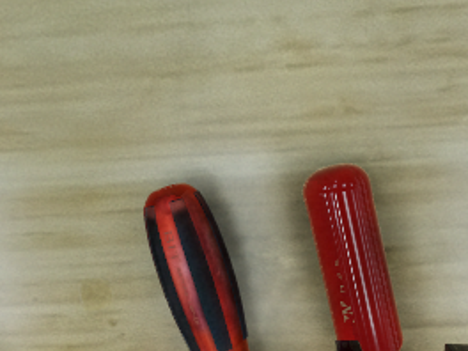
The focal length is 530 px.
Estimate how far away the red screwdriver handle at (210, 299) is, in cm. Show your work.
Real span: about 2.9 cm
Endpoints: (172, 312), (239, 290)
Span in the image = sqrt((239 - 172)^2 + (312 - 290)^2) = 71 px
Depth = focal length * real span / span in the image = 530 * 2.9 / 71 = 21.6 cm
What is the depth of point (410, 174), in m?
0.228
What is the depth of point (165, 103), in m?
0.226
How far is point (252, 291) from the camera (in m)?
0.243
